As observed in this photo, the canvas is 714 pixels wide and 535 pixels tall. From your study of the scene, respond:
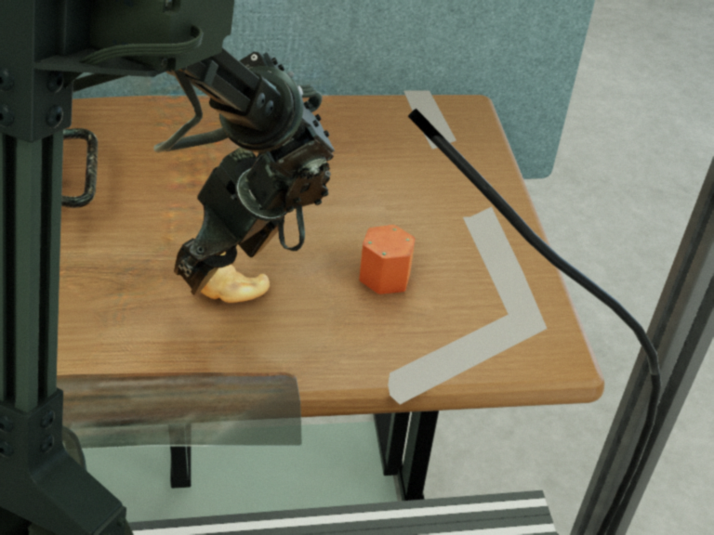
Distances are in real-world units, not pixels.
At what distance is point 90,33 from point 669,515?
1.331 metres

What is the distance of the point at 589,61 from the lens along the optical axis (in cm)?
248.5

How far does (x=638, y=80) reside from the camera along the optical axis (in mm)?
2434

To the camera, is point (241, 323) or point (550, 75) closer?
point (241, 323)

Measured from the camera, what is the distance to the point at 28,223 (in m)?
0.387

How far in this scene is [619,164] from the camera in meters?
2.158

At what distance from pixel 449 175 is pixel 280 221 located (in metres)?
0.273

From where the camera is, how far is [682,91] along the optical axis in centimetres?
240.9

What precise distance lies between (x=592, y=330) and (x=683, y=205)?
0.461m

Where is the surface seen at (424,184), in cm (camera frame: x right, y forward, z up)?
(6.2, 91.7, 7.7)

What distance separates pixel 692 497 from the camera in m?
1.512

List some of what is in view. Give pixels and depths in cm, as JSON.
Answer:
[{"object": "hexagonal block", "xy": [394, 274], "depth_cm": 79.1}]

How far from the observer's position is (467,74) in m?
1.032

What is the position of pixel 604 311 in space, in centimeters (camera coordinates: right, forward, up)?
(45.1, 180.7, -8.0)

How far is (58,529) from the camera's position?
451mm

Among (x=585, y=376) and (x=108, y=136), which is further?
(x=108, y=136)

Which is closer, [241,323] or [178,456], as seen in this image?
[241,323]

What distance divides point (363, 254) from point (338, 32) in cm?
29.3
